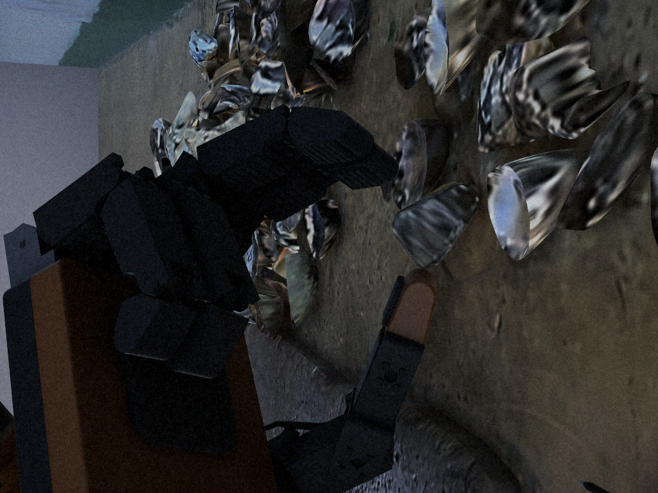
Distance of the shell @ (228, 96) relative to the grey shell @ (435, 217)?
Answer:
376 mm.
Determine the length of the grey shell @ (435, 217).
Answer:
42 mm.
So how far away from us is the shell @ (228, 96) in this picture?
Answer:
771 mm.
I'd like the distance from the camera to the grey shell @ (435, 217).
Answer:
436 mm.
Give me the depth of the oyster shell @ (601, 178).
Answer:
332 mm.
